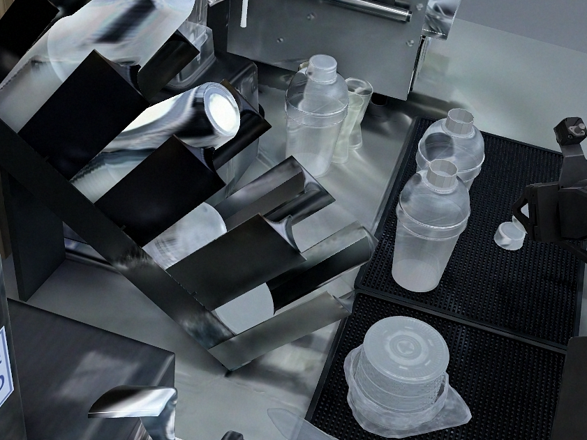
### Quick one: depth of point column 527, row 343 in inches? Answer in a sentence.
I'd estimate 43.7 inches.

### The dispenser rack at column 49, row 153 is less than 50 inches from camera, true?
yes

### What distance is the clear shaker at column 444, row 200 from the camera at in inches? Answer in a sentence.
The clear shaker at column 444, row 200 sits about 41.2 inches away.

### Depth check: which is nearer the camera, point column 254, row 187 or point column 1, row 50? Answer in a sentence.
The closer one is point column 1, row 50.

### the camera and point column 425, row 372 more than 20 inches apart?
yes

